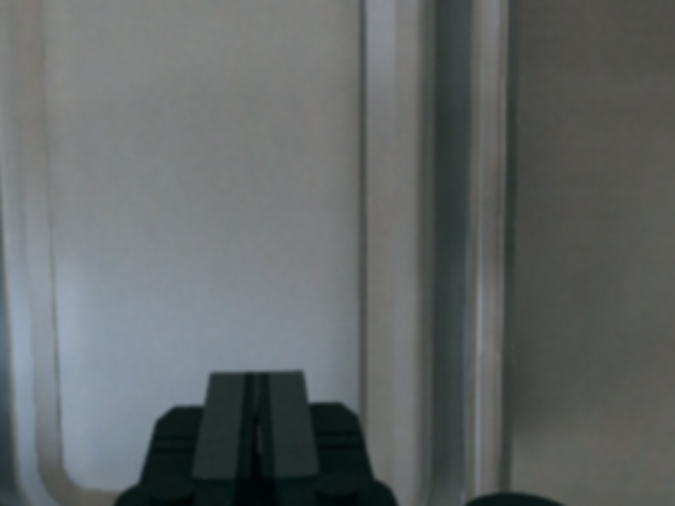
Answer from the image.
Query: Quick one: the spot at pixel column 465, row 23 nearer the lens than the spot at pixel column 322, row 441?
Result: nope
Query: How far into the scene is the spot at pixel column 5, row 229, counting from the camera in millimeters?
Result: 226
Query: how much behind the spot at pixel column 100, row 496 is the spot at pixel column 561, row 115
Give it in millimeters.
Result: 47
